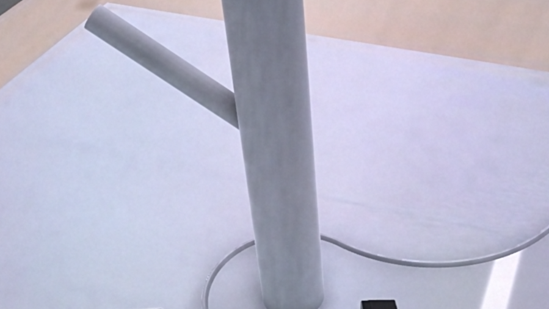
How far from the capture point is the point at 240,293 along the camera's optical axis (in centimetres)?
26.0

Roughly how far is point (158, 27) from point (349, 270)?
0.747ft

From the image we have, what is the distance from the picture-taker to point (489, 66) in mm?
385

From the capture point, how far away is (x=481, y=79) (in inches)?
14.82

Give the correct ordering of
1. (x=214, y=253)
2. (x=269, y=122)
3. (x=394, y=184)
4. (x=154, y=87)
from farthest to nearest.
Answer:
(x=154, y=87)
(x=394, y=184)
(x=214, y=253)
(x=269, y=122)

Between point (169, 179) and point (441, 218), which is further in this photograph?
point (169, 179)

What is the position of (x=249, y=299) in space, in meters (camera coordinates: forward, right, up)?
(0.258, -0.008, -0.047)

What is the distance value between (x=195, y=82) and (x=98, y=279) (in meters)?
0.111

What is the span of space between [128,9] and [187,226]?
0.197 m

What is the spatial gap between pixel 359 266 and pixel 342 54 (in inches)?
6.50

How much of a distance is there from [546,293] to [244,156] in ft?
0.354

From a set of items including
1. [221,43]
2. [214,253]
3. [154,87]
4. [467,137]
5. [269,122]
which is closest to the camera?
[269,122]

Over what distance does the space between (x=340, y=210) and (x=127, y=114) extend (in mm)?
122

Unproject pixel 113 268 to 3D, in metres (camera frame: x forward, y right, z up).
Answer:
(0.296, -0.059, -0.042)

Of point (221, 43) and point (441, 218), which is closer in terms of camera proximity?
point (441, 218)

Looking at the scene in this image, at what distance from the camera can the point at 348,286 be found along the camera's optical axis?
25.9 centimetres

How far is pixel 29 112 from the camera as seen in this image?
384mm

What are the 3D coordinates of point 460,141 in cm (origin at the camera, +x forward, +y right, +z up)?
(33.9, 8.0, 0.6)

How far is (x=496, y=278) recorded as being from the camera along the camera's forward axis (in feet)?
0.838

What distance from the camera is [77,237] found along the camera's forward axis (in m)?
0.311

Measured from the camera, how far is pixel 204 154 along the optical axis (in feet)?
1.136

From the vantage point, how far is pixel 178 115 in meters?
0.372
